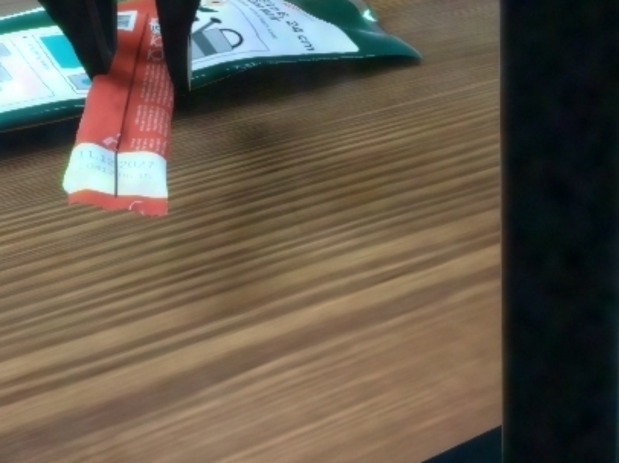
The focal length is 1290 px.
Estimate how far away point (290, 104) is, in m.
0.573
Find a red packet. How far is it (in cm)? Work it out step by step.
Location: (104, 165)
Endpoints: (85, 101), (173, 106)
Apparent size = √((173 − 85)² + (106 − 101)²) = 88 px
Actual size ≈ 3.0 cm
Depth = focal length × actual size ÷ apparent size = 1290 × 3.0 ÷ 88 = 44.0 cm
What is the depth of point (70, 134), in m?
0.539
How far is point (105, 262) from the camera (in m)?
0.442
